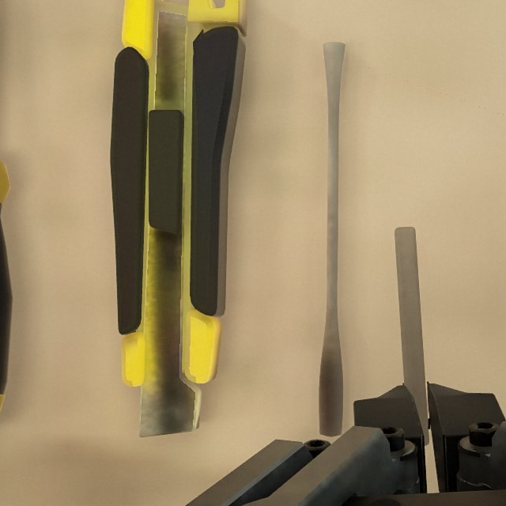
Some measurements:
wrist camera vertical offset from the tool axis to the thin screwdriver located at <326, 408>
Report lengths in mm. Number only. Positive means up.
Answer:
-21
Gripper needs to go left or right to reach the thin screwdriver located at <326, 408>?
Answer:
left
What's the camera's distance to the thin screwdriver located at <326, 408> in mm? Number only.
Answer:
282
